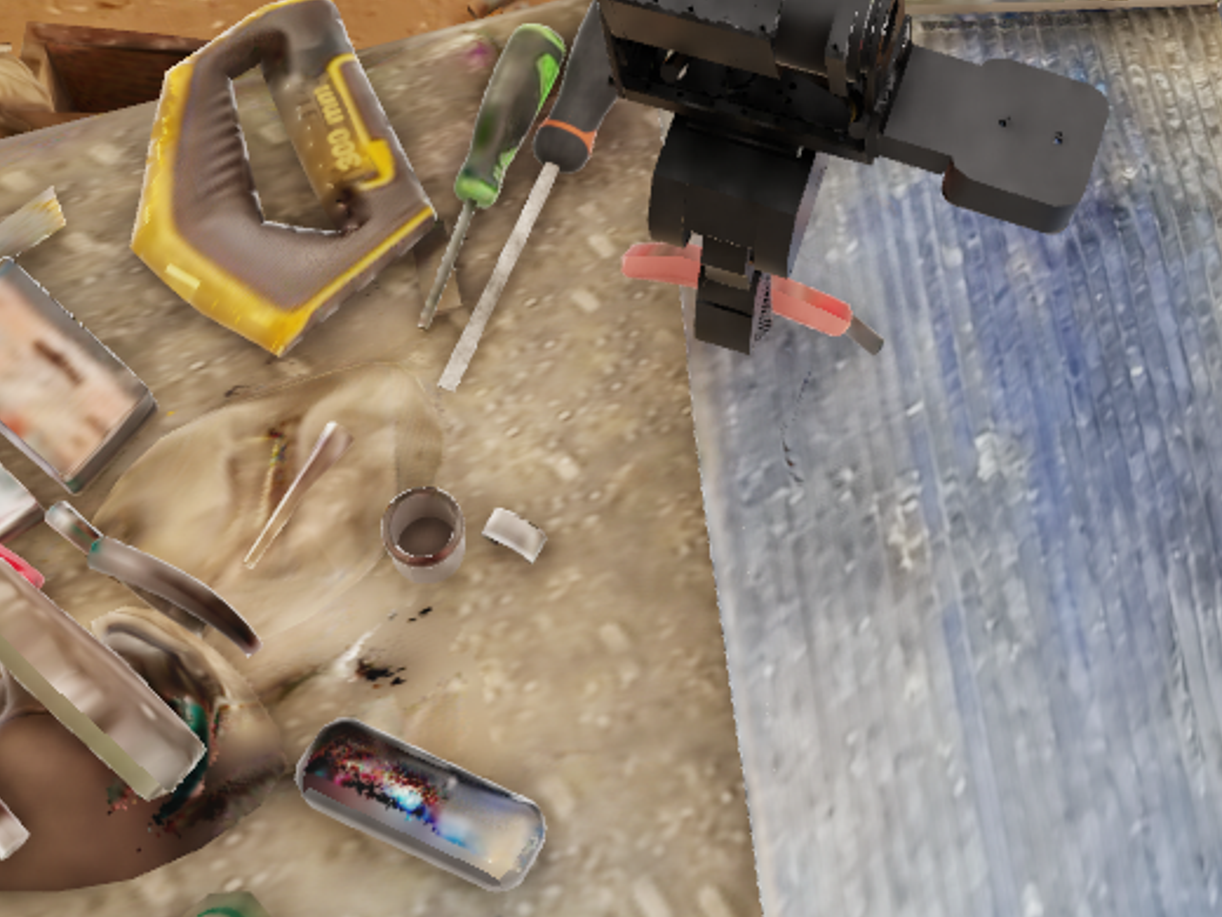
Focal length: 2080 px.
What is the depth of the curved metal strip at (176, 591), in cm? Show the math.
True span ~ 8.5 cm
Edge pixels: (91, 544), (258, 637)
Span in the image = sqrt((258 - 91)**2 + (637 - 544)**2) = 191 px
Distance from the camera = focal length * true span / span in the image = 2080 * 8.5 / 191 = 92.6 cm
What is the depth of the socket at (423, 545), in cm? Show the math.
True span ~ 4.4 cm
Edge pixels: (423, 486), (423, 583)
Span in the image = 583 - 486 = 97 px
Distance from the camera = focal length * true span / span in the image = 2080 * 4.4 / 97 = 94.4 cm
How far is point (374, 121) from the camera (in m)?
1.010
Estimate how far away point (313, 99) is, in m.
1.004
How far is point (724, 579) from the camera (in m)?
0.893
